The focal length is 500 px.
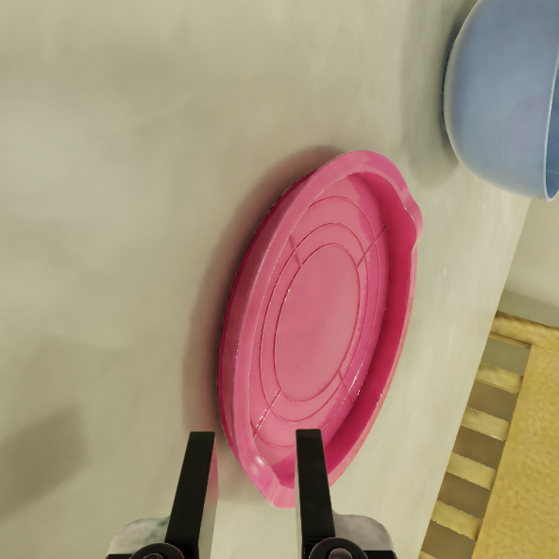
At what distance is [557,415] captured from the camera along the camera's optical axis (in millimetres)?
619

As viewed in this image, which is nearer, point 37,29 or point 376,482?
point 37,29

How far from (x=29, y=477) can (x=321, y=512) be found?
83 millimetres

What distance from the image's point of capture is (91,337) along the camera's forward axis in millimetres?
146

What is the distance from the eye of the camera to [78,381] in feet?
0.476

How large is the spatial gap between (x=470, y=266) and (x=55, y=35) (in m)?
0.444

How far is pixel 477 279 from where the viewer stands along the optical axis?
1.719 ft

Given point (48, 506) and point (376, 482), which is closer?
point (48, 506)

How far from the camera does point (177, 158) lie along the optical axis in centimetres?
16.0

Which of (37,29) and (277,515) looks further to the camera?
(277,515)

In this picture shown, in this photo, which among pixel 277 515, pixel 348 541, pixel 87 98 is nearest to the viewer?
pixel 348 541

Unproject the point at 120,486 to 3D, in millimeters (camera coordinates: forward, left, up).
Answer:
(167, 53, -69)

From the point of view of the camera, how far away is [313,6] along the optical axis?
20.3 centimetres

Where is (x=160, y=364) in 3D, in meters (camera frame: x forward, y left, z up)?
(0.171, 0.041, -0.029)

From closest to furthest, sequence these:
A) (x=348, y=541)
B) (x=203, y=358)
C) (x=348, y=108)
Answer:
(x=348, y=541), (x=203, y=358), (x=348, y=108)

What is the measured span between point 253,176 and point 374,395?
176 mm

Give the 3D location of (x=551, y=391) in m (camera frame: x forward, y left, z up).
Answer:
(0.629, -0.341, -0.140)

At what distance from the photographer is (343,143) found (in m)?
0.243

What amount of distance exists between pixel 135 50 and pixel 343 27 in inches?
4.67

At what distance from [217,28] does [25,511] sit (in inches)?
6.16

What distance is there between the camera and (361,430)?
0.968 ft

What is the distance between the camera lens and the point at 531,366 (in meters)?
0.644

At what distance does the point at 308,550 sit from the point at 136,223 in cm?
10.0
